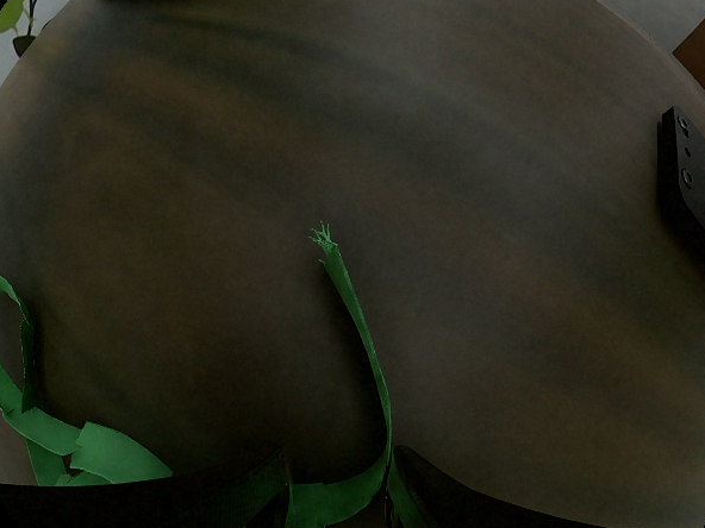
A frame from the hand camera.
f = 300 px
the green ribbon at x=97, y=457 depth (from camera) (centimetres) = 6.3
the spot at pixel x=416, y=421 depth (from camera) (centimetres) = 7.4
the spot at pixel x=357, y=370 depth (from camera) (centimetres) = 7.7
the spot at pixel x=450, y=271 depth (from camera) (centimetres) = 8.0
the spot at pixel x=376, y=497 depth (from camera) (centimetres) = 7.1
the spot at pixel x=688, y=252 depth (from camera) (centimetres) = 7.6
